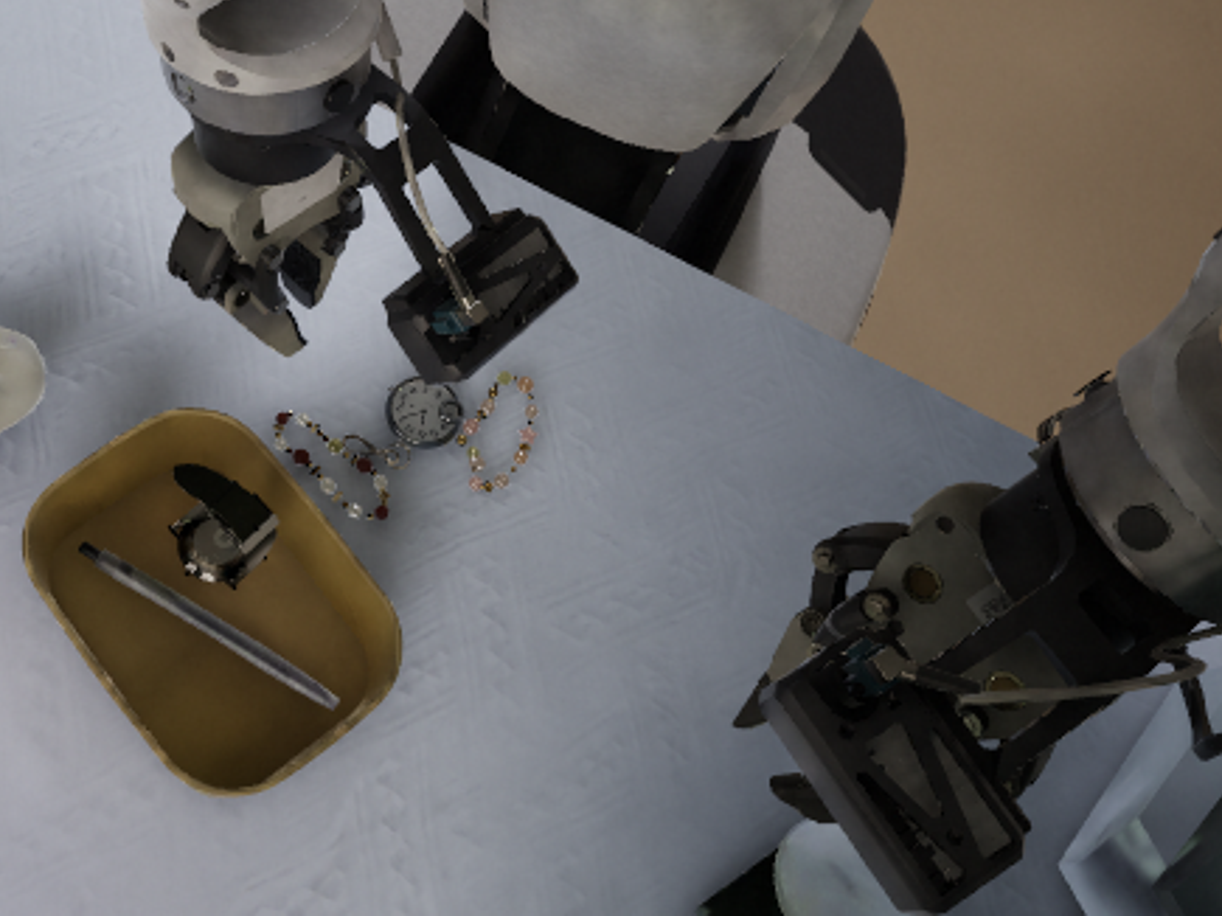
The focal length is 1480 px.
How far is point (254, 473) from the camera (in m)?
0.714
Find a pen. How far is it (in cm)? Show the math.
Pixel: (186, 611)
Opposite edges: (80, 545), (336, 703)
Apparent size = √((336 − 80)² + (703 − 545)²) = 301 px
True size ≈ 14.2 cm
Depth = focal length × true size / apparent size = 1480 × 14.2 / 301 = 69.8 cm
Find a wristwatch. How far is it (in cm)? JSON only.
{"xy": [223, 538], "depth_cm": 71.6}
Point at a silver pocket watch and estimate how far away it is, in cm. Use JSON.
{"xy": [417, 425], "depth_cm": 76.8}
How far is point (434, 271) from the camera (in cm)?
52.9
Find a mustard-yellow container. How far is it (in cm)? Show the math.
Pixel: (130, 495)
Opposite edges: (97, 449), (328, 749)
Apparent size = √((328 − 97)² + (749 − 449)²) = 379 px
True size ≈ 17.2 cm
Depth = focal length × true size / apparent size = 1480 × 17.2 / 379 = 67.2 cm
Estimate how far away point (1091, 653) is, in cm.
38.9
